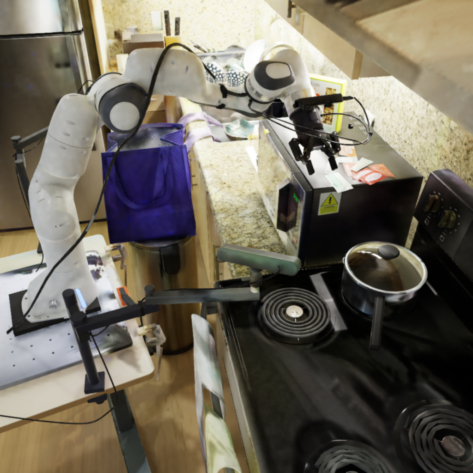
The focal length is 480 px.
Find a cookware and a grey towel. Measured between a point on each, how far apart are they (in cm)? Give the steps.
Cookware: pixel (396, 276), depth ≈ 115.1 cm
Grey towel: pixel (206, 362), depth ≈ 114.7 cm
Offset across the image ≈ 50.4 cm
Depth offset = 115.1 - 114.7 = 0.4 cm
Distance = √(offset across the image² + depth offset²) = √(50.4² + 0.4²) = 50.4 cm
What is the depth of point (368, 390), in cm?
103.5
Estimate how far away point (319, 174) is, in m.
1.322
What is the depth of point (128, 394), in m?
2.098
